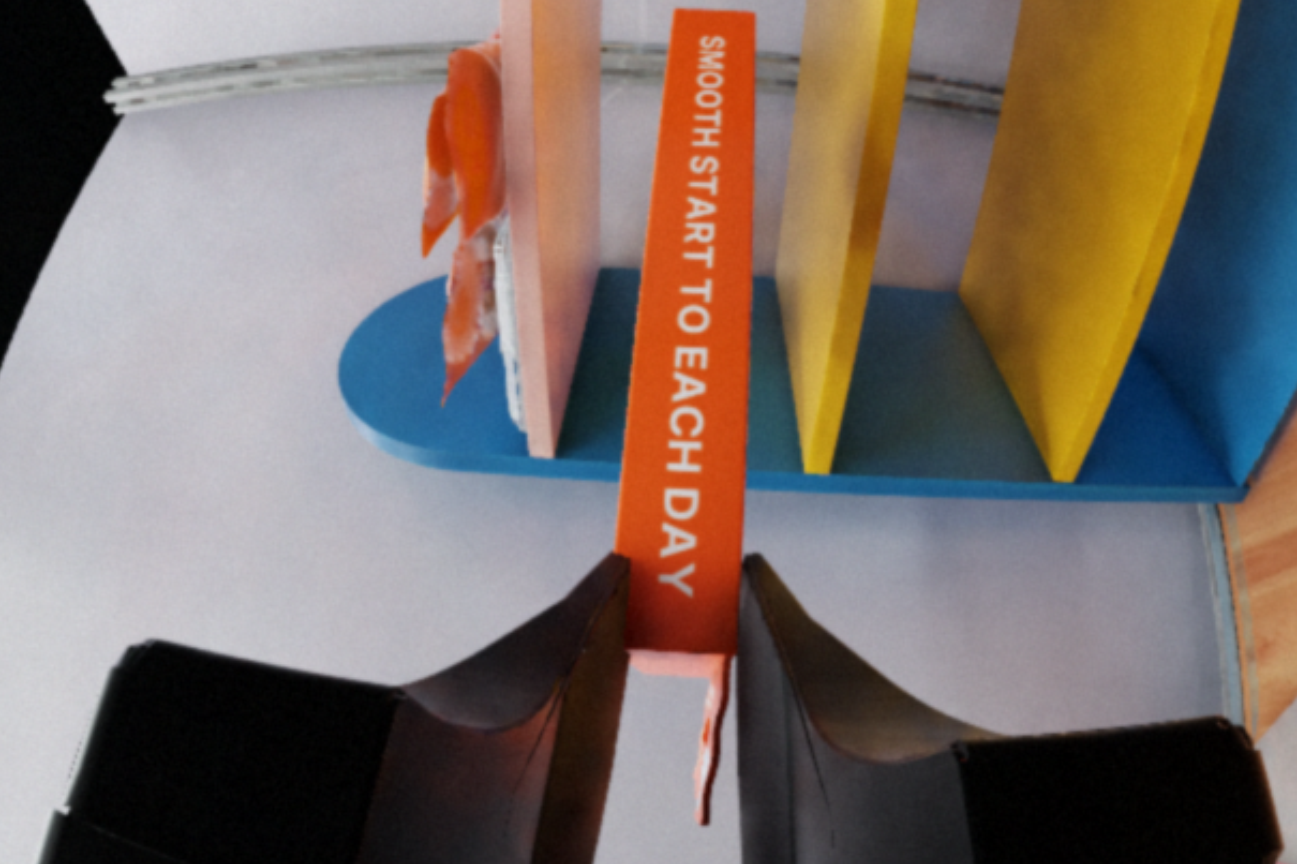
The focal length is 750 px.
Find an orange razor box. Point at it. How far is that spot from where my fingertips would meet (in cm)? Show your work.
Where the fingertips would meet: at (689, 544), depth ≈ 14.2 cm
Orange razor box: at (672, 447), depth ≈ 14.4 cm
Forward = object depth − fingertip depth = 14.4 − 14.2 = 0.2 cm
Right of the fingertips ≈ -0.3 cm
Down from the fingertips ≈ -1.9 cm
Total distance = √(forward² + right² + down²) = √(0.2² + (-0.3)² + (-1.9)²) = 1.9 cm
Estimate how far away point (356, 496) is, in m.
0.440
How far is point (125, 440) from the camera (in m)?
0.445
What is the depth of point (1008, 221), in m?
0.423
